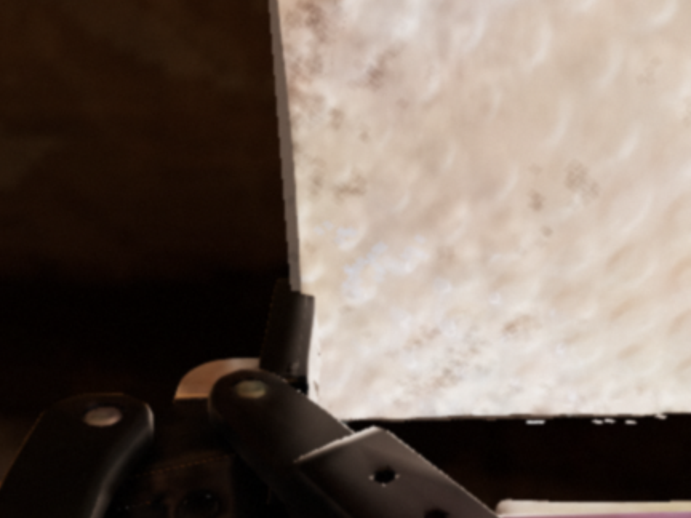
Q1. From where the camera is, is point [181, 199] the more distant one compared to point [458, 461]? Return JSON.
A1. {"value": false}

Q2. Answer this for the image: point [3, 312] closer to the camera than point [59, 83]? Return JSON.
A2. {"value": false}

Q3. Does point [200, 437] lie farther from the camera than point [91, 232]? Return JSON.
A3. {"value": false}

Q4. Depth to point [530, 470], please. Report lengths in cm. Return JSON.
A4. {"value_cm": 29.9}

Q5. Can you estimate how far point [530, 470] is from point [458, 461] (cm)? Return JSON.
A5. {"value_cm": 2.4}

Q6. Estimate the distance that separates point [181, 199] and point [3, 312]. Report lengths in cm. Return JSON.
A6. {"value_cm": 9.0}

